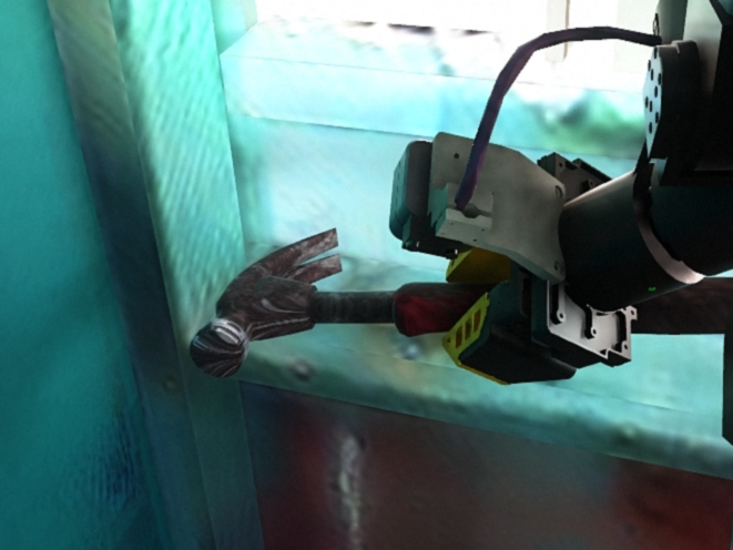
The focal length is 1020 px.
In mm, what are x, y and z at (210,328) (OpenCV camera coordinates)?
(-81, 28, 528)

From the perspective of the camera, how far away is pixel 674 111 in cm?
35.1

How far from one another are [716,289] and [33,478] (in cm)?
42.2

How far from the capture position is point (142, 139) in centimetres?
62.3

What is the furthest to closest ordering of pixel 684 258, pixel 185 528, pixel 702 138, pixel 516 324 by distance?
pixel 185 528 > pixel 516 324 > pixel 684 258 > pixel 702 138

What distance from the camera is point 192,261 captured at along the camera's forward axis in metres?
0.709

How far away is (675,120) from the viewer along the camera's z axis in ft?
1.161

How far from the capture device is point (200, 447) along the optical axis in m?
0.765

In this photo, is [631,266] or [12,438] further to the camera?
[12,438]

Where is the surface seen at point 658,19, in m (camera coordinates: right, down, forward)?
(0.133, -0.117, 0.464)

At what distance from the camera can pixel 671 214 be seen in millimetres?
419

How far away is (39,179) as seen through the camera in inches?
23.66

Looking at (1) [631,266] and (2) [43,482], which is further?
(2) [43,482]

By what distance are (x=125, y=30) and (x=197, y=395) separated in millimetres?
279

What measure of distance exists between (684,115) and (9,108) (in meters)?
0.377

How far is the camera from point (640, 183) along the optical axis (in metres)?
0.443

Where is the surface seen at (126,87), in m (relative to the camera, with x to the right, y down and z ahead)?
(-0.140, -0.110, 0.599)

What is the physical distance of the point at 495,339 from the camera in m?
0.476

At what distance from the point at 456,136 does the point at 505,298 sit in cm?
7.7

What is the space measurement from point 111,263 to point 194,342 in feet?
0.588

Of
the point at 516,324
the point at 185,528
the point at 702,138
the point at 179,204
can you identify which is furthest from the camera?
the point at 185,528

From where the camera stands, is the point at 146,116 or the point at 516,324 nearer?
the point at 516,324

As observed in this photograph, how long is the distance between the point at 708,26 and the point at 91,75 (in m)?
0.382
